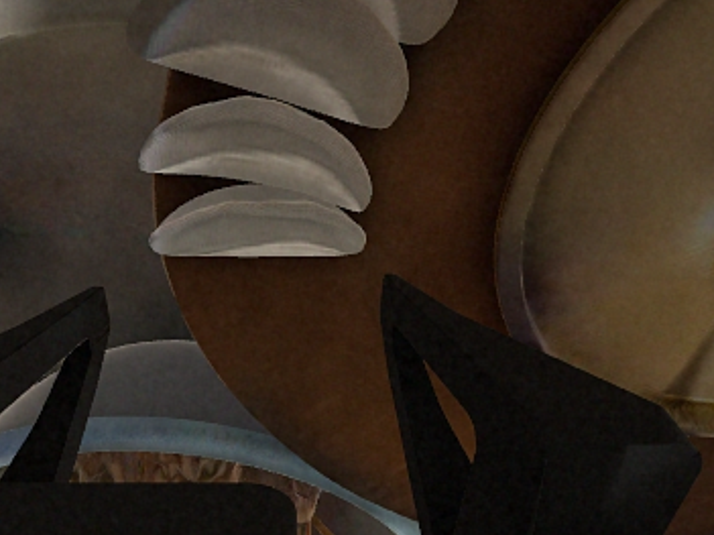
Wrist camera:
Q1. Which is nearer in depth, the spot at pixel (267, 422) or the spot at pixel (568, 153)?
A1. Pretty sure it's the spot at pixel (568, 153).

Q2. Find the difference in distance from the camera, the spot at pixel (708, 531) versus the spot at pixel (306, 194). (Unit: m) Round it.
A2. 0.14 m, approximately.

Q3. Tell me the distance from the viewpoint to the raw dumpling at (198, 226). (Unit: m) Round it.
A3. It's 0.14 m away.

